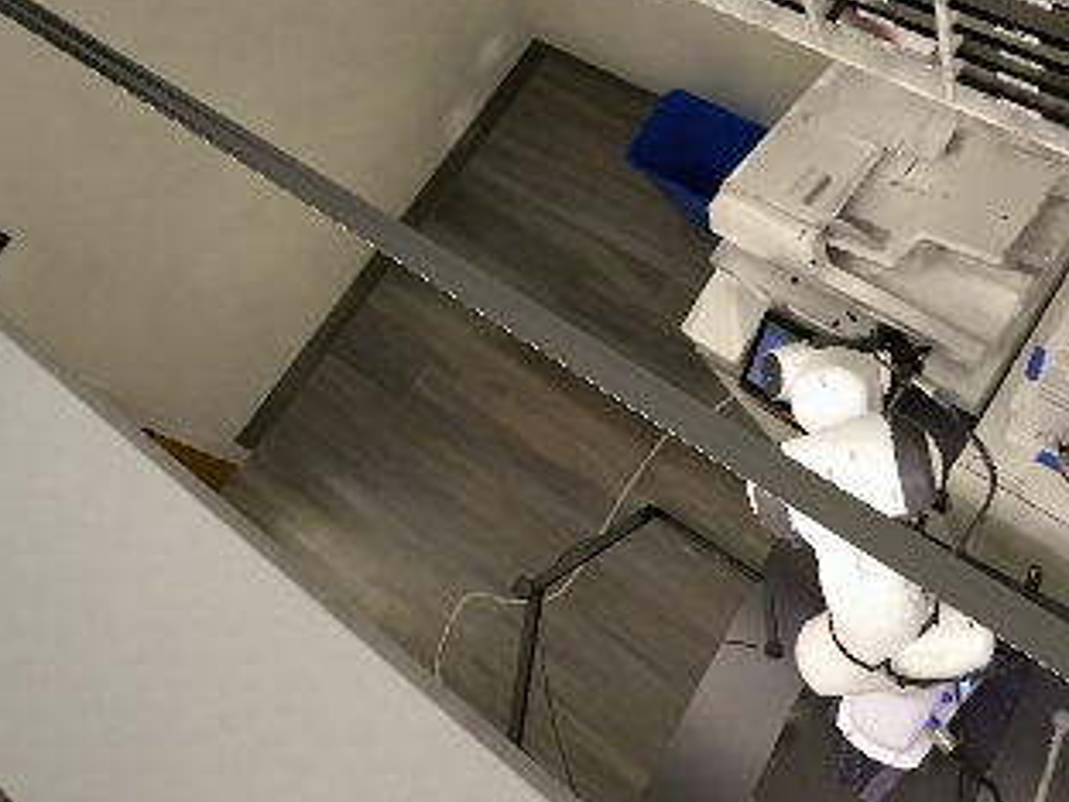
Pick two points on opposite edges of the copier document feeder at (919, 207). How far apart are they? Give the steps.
Actual span ≈ 53.8 cm
Edge pixels: (772, 130), (1044, 272)
Span in the image = √((1044 − 772)² + (272 − 130)²) = 307 px
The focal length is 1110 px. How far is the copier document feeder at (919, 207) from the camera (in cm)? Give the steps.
Depth = focal length × actual span ÷ span in the image = 1110 × 53.8 ÷ 307 = 194.5 cm
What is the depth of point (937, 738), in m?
1.66
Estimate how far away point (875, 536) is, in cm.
22.6
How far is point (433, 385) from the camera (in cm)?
344.6
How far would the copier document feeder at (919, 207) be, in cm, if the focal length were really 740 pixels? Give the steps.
Depth = focal length × actual span ÷ span in the image = 740 × 53.8 ÷ 307 = 129.7 cm
